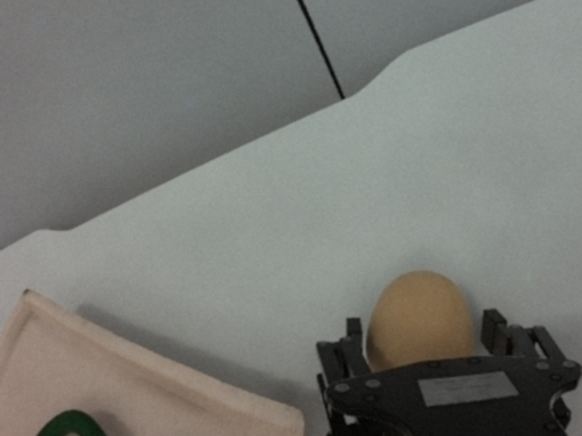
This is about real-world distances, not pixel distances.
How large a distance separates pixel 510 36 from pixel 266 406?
0.31 meters

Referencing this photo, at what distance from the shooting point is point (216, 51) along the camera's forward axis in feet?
0.95

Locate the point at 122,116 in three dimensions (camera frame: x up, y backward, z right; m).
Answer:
(0.079, -0.319, -0.134)

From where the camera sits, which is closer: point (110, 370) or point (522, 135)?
point (110, 370)

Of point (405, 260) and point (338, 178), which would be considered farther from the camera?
point (338, 178)

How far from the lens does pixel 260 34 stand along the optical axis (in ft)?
0.94

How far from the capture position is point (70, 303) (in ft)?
1.09

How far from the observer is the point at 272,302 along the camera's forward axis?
26.7 cm

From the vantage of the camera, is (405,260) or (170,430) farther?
(405,260)

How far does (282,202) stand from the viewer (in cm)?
29.9

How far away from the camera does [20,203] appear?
0.37m

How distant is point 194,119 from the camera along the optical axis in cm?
34.0

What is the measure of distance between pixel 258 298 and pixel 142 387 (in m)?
0.09

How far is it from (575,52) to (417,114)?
0.457 ft

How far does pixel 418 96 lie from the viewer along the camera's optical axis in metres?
0.30

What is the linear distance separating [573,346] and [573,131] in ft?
0.46

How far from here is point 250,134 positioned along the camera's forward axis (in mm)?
368

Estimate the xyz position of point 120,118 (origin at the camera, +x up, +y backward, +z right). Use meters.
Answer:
(0.078, -0.319, -0.136)

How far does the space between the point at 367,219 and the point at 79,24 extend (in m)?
0.23

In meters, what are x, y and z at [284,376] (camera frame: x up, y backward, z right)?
(-0.093, -0.242, -0.003)

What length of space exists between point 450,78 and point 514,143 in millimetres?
75
